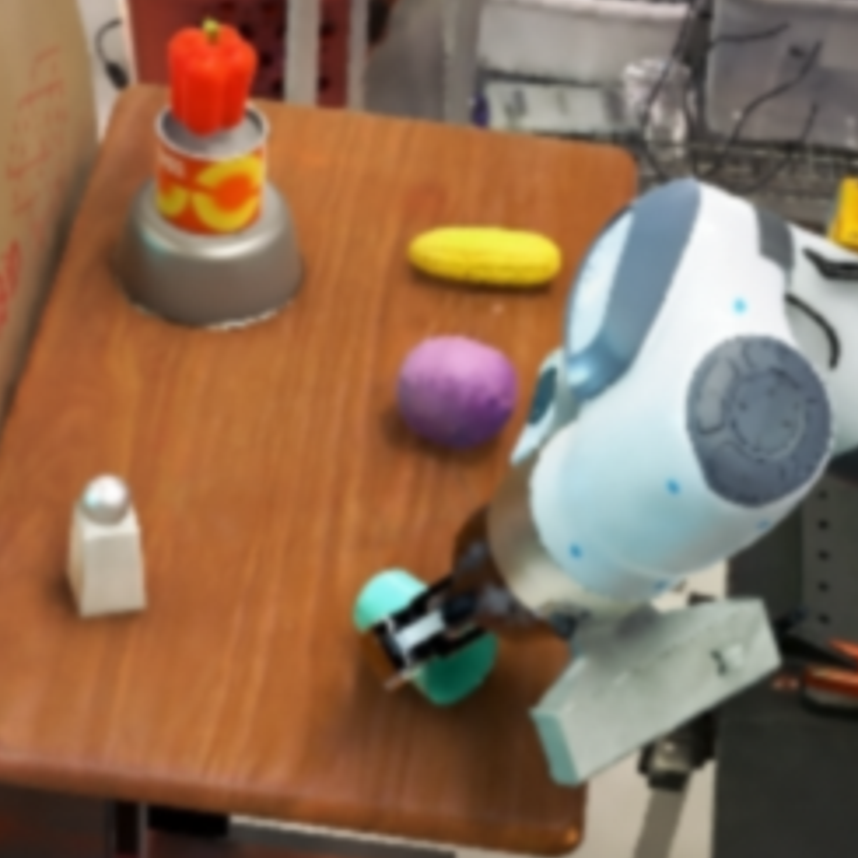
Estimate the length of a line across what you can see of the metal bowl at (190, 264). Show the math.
Actual size ≈ 11.3 cm
Edge pixels: (116, 248), (304, 260)
Apparent size = sqrt((304 - 116)^2 + (260 - 248)^2) = 188 px
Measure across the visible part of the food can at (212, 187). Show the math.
Actual size ≈ 6.1 cm
Edge pixels: (158, 184), (261, 191)
Apparent size = sqrt((261 - 158)^2 + (191 - 184)^2) = 103 px
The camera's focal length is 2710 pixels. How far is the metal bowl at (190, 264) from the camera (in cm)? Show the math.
Depth = focal length * actual size / apparent size = 2710 * 11.3 / 188 = 162.9 cm
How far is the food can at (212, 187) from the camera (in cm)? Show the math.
Depth = focal length * actual size / apparent size = 2710 * 6.1 / 103 = 160.5 cm
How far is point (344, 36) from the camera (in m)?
2.976
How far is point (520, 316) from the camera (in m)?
1.649
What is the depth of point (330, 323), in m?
1.628
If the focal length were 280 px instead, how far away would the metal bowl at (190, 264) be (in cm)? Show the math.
Depth = focal length * actual size / apparent size = 280 * 11.3 / 188 = 16.8 cm
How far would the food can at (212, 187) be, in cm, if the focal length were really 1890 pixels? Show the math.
Depth = focal length * actual size / apparent size = 1890 * 6.1 / 103 = 111.9 cm
